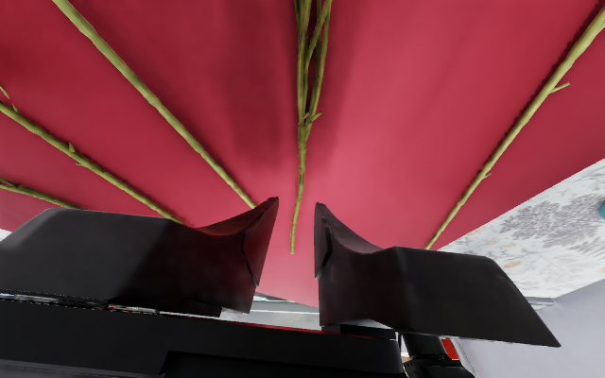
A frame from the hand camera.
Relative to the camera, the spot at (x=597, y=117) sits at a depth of 13.9 cm.
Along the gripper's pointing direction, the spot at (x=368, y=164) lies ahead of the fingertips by 4.6 cm.
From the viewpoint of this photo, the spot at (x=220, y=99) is 13.1 cm away.
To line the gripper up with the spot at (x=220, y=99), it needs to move 6.0 cm to the left.
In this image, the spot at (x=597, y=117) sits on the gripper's right.
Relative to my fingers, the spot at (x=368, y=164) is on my right.
